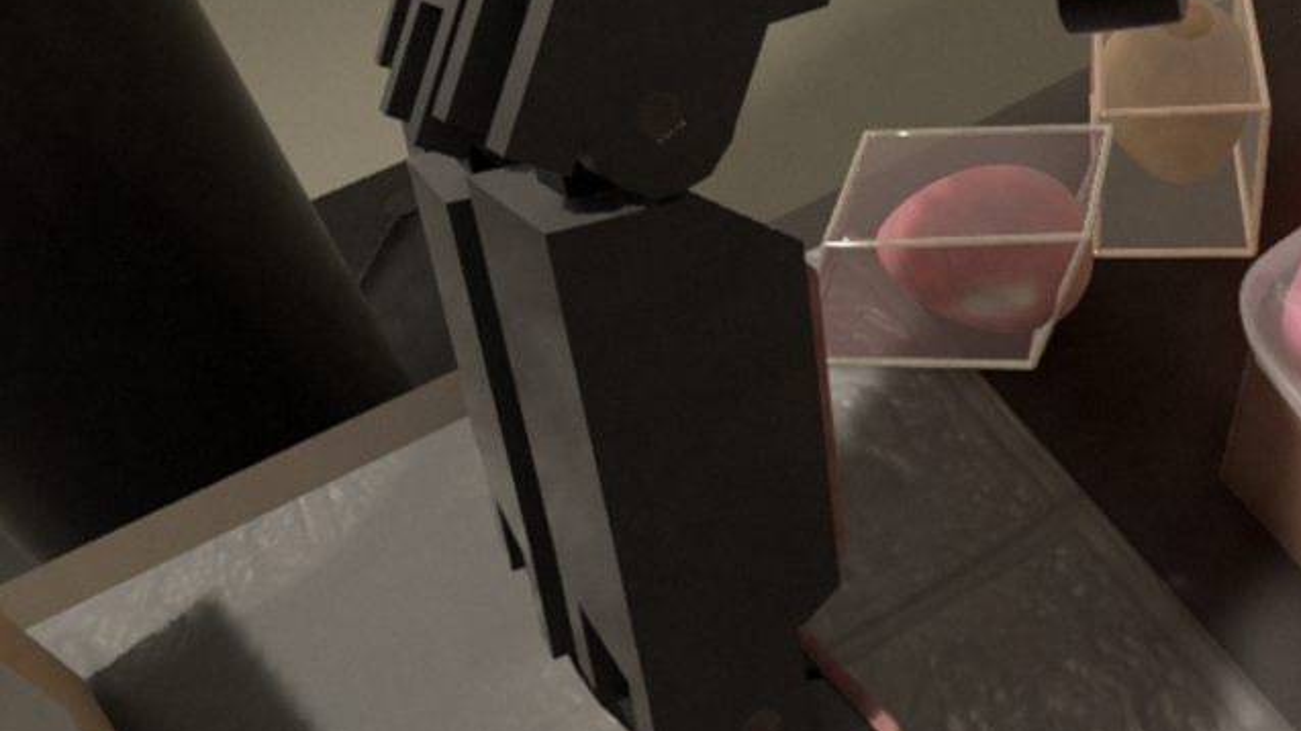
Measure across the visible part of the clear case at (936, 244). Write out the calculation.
True size ~ 6.2 cm
Edges: (823, 242), (1092, 247)
Size in pixels = sqrt((1092 - 823)**2 + (247 - 242)**2) = 269 px
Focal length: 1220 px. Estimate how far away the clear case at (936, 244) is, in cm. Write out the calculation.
Distance = focal length * true size / size in pixels = 1220 * 6.2 / 269 = 28.1 cm
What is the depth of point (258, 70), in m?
1.751
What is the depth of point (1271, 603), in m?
0.264
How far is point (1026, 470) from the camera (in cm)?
29.3
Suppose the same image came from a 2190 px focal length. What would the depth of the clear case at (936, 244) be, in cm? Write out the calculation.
Distance = focal length * true size / size in pixels = 2190 * 6.2 / 269 = 50.5 cm
